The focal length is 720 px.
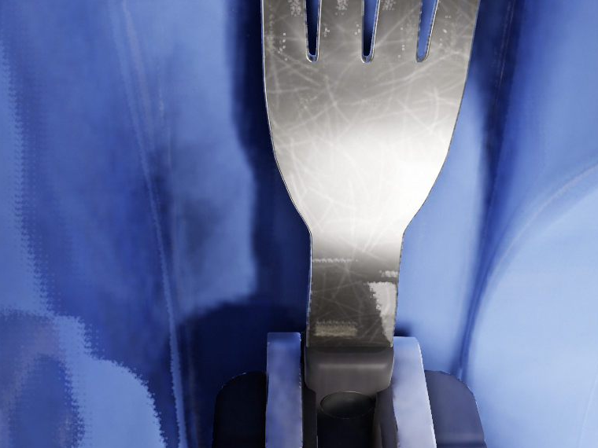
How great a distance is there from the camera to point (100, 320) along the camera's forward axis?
0.269 ft

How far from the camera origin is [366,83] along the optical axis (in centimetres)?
7.4

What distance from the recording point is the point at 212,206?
0.325 ft

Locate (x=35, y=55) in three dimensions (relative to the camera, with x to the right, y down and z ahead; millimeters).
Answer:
(-22, -14, 61)

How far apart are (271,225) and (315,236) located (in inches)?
0.85

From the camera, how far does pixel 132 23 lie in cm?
8.0

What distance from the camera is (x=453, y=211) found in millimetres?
97

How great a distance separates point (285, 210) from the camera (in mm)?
100

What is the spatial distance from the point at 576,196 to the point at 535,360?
0.139 ft

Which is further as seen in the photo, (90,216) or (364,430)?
(364,430)

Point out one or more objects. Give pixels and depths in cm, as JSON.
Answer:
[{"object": "fork", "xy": [346, 179], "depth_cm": 7.9}]

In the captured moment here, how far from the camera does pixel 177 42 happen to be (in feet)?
0.27

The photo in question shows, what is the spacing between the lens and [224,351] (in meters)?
0.12

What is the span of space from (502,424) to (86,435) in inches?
2.69

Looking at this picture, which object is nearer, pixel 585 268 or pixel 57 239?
pixel 57 239

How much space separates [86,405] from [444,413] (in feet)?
0.15

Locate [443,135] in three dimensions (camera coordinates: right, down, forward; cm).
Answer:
(1.5, -0.9, 7.7)
